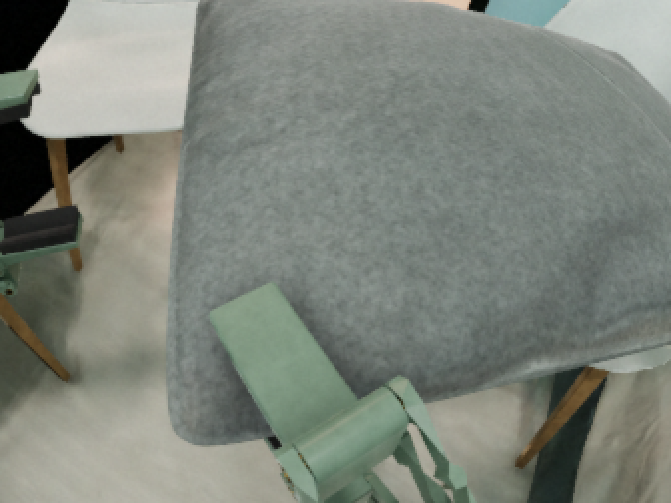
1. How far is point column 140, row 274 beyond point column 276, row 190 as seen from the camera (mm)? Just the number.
816
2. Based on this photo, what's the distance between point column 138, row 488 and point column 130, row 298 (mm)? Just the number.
387
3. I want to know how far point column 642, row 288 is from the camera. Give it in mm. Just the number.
170
